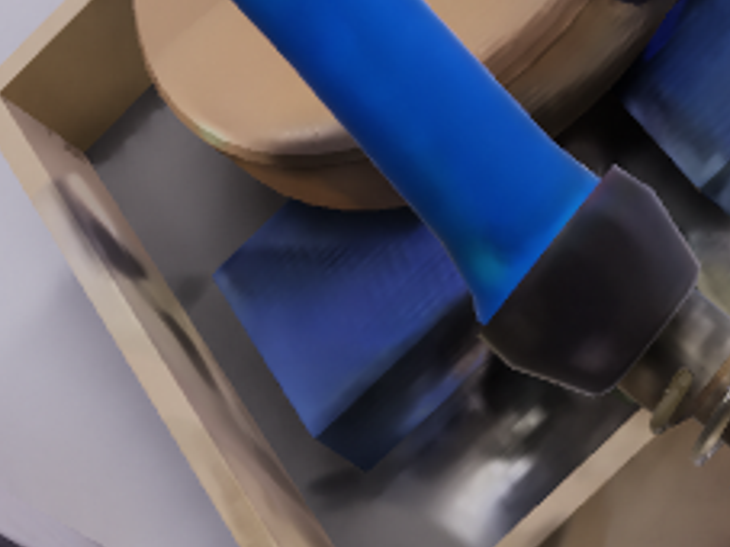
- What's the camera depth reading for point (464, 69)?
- Roughly 29.0 cm.
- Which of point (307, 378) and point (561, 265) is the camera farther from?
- Point (307, 378) is farther.
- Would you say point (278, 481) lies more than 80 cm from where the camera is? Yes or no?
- No
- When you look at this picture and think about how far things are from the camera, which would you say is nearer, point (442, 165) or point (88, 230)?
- The closer one is point (442, 165).
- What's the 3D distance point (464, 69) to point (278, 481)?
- Somewhere around 9.9 cm.
